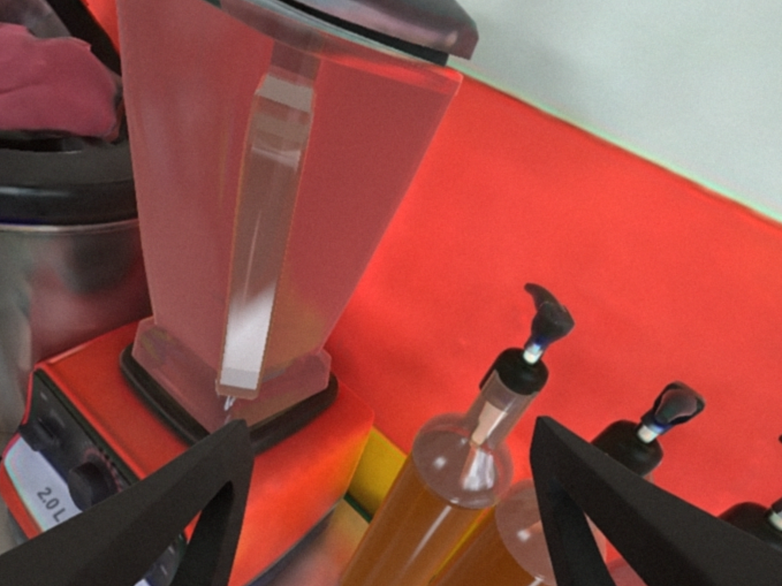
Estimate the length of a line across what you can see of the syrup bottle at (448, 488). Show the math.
Real size ≈ 6.3 cm
Endpoints: (407, 457), (482, 514)
Size in the image = √((482 − 407)² + (514 − 457)²) = 94 px
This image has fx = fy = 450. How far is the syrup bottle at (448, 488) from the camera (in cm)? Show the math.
Distance from the camera = focal length × real size / size in the image = 450 × 6.3 / 94 = 30.2 cm
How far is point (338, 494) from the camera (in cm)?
40.4
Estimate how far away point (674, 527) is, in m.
0.06
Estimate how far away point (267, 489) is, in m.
0.29
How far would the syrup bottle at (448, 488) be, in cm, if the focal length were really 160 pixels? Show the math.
Distance from the camera = focal length × real size / size in the image = 160 × 6.3 / 94 = 10.7 cm
